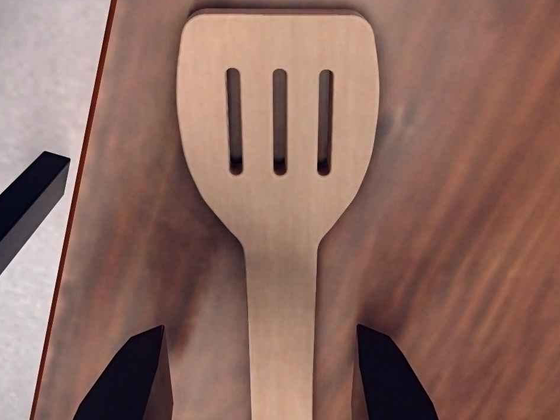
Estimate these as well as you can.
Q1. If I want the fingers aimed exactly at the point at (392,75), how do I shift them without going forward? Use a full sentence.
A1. To face the point at (392,75) head-on, the hand should translate 0.030 m right and 0.073 m up.

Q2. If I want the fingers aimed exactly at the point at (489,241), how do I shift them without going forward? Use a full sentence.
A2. To face the point at (489,241) head-on, the hand should translate 0.057 m right and 0.030 m up.

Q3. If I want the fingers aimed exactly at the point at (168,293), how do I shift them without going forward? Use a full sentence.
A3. To face the point at (168,293) head-on, the hand should translate 0.025 m left and 0.014 m up.

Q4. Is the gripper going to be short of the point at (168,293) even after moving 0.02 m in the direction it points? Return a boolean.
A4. false

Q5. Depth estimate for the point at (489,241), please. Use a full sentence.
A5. In camera coordinates, the point at (489,241) has a depth of 0.160 m.

